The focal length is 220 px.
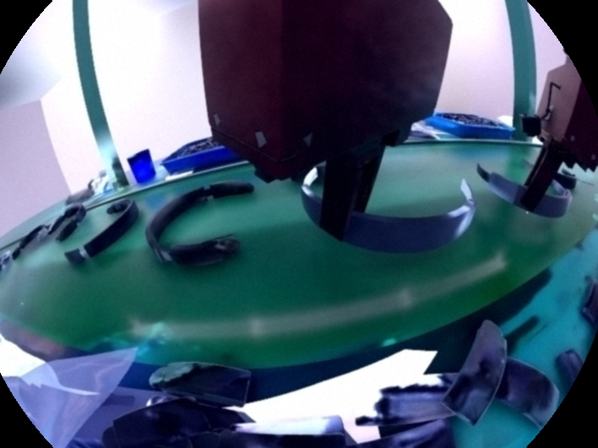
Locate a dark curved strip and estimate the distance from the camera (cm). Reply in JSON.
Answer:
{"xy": [482, 376], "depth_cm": 6.7}

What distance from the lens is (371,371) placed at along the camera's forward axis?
95 mm

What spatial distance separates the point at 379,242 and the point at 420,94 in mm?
103

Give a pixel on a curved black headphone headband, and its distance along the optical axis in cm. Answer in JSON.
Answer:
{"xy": [182, 202], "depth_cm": 31.4}

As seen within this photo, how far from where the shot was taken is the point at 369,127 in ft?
0.26

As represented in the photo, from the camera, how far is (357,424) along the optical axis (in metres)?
0.08

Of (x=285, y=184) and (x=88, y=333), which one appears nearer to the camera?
(x=88, y=333)

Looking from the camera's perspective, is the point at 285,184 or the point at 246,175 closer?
the point at 285,184

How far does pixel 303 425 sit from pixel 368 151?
134 millimetres

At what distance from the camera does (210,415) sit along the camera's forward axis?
3.46 inches

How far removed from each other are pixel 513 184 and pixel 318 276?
0.26 m

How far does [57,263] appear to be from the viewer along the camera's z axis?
0.813 ft

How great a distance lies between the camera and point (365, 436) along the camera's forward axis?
74 millimetres

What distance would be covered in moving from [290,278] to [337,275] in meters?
0.04

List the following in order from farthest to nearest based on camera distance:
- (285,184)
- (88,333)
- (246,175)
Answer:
(246,175) → (285,184) → (88,333)

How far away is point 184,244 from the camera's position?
25.1cm

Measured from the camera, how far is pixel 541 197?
144 millimetres

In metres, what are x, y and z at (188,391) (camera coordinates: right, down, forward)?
(-0.060, 0.094, 0.090)

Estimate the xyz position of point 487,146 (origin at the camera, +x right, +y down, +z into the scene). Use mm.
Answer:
(539, -218, 453)

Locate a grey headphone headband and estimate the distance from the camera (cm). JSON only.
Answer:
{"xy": [508, 191], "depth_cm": 18.7}
